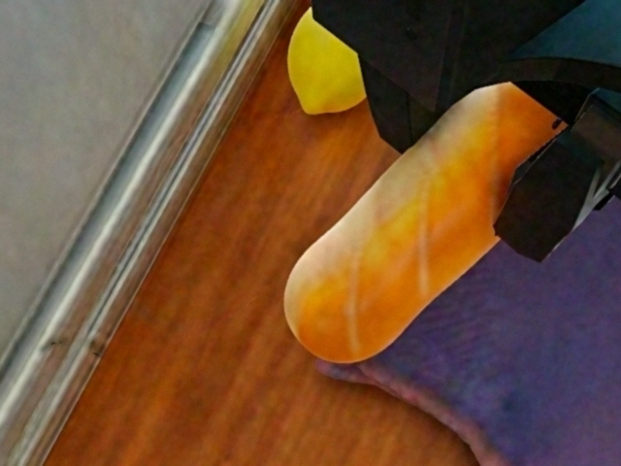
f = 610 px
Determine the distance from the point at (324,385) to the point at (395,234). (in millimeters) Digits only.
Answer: 104
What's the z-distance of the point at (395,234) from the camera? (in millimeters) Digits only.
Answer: 146
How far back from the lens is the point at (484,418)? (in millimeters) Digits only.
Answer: 199
